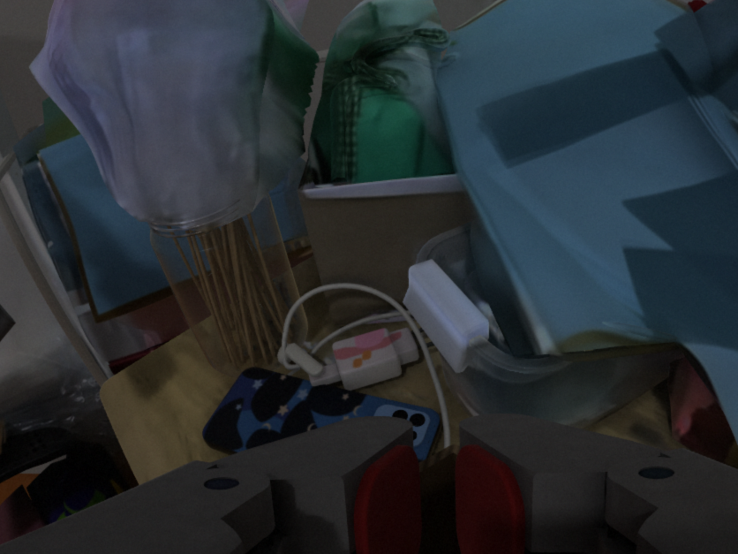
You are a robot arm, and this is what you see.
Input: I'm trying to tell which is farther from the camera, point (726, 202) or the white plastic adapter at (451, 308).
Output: point (726, 202)
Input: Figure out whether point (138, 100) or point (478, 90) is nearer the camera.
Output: point (138, 100)
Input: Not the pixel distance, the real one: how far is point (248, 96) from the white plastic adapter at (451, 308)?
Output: 0.185 meters
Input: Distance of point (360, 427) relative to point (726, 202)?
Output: 0.364 meters
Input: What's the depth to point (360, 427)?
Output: 0.120 meters
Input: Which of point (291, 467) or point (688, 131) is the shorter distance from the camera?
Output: point (291, 467)
